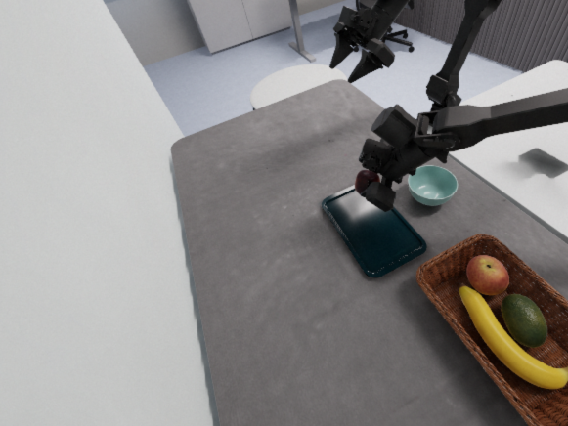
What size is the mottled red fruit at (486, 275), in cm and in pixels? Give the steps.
Physical size ≈ 6.9 cm
Edges: (474, 288), (500, 262)
Size in pixels = sqrt((500 - 474)^2 + (288 - 262)^2) = 37 px
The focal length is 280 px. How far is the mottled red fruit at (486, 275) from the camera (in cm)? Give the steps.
Depth = focal length * physical size / size in pixels = 280 * 6.9 / 37 = 52.2 cm
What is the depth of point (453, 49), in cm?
79.7
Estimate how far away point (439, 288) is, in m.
0.59
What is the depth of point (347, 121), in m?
1.06
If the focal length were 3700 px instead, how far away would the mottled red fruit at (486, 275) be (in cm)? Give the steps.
Depth = focal length * physical size / size in pixels = 3700 * 6.9 / 37 = 690.0 cm
